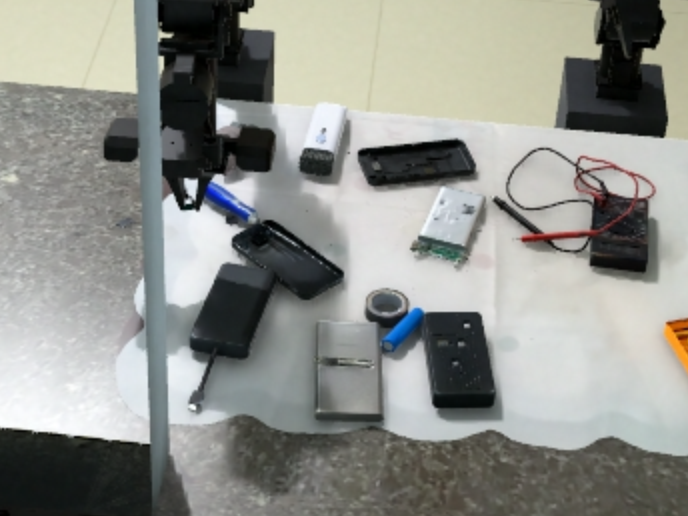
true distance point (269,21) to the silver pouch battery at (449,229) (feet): 6.2
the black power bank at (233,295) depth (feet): 6.3
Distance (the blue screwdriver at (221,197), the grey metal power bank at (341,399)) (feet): 1.2
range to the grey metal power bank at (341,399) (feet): 6.0
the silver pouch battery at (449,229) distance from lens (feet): 6.8
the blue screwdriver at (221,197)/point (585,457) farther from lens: blue screwdriver at (221,197)
